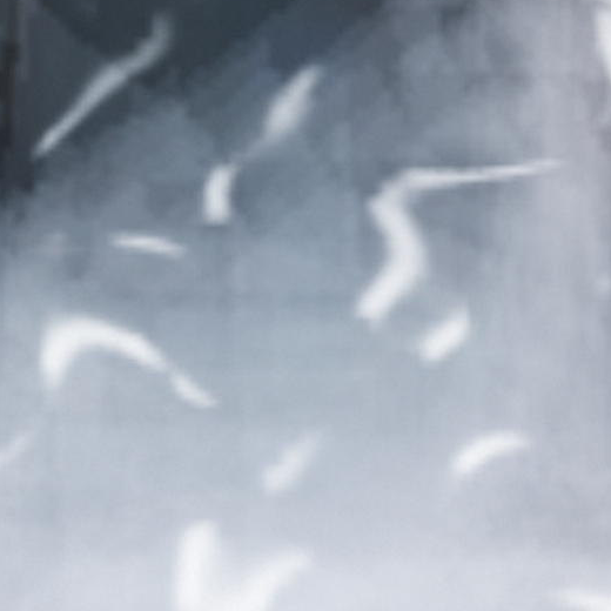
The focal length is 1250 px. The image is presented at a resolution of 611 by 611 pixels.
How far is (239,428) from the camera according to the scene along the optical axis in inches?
3.27

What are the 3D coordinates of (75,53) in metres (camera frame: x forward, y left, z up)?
(0.092, 0.017, 0.019)

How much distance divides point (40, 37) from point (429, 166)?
3.1 centimetres

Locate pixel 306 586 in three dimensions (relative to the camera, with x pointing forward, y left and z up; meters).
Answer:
(0.080, 0.000, -0.018)

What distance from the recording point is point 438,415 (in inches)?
3.28

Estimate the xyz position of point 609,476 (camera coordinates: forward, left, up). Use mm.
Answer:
(82, -20, -11)

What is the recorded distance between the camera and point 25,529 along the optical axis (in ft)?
0.266

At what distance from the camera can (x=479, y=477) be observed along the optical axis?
0.269ft

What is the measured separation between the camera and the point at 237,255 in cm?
8.7

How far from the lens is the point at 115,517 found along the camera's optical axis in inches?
3.20

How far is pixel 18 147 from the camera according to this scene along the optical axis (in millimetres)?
90

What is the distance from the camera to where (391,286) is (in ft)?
0.283

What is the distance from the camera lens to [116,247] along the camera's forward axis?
0.286 ft
